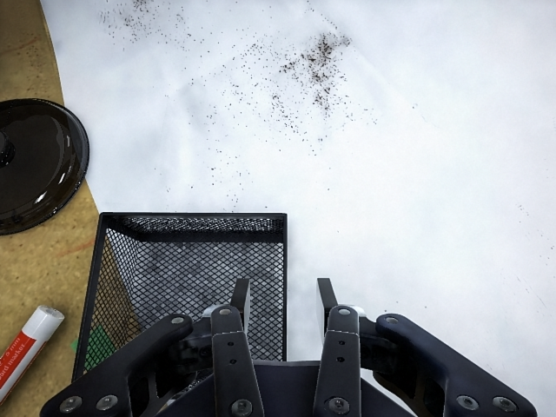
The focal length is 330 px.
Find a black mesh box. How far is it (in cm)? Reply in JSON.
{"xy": [163, 236], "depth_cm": 25.3}
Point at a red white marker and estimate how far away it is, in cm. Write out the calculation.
Position in the image: (22, 354)
Opposite edges: (10, 344), (32, 360)
Apparent size = √((32 − 10)² + (360 − 344)²) = 27 px
Actual size ≈ 1.8 cm
Depth = focal length × actual size ÷ apparent size = 330 × 1.8 ÷ 27 = 22.0 cm
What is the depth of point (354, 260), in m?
0.253
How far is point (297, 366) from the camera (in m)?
0.110
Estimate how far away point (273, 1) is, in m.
0.331
